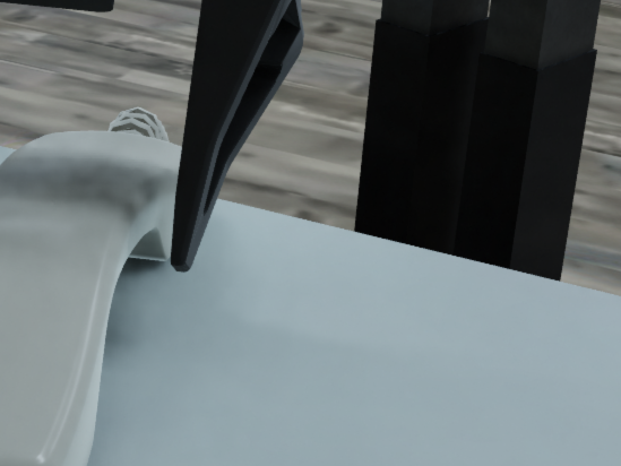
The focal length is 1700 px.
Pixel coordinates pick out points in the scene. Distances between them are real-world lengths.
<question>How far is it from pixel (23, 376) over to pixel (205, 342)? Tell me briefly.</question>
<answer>Estimated: 3.6 in.</answer>
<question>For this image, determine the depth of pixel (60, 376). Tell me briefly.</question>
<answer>Roughly 14.2 in.</answer>
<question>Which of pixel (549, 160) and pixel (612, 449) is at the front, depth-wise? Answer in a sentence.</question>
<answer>Pixel (612, 449) is the nearer one.</answer>
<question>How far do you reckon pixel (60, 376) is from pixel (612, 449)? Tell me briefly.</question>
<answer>Looks like 5.4 in.</answer>
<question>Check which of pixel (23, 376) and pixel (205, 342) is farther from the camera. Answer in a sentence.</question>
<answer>That's pixel (205, 342).</answer>
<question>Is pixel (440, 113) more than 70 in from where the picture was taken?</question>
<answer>no</answer>
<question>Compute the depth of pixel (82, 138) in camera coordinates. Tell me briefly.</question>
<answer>20.2 in from the camera.</answer>
